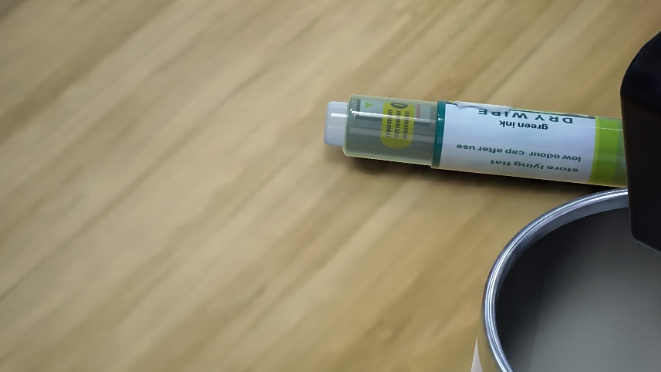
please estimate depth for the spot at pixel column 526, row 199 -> 70.6 centimetres.
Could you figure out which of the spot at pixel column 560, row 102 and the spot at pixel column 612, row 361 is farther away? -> The spot at pixel column 560, row 102.
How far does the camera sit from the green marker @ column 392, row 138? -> 70.0 centimetres.
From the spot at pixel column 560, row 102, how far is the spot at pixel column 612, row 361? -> 17.0 centimetres.
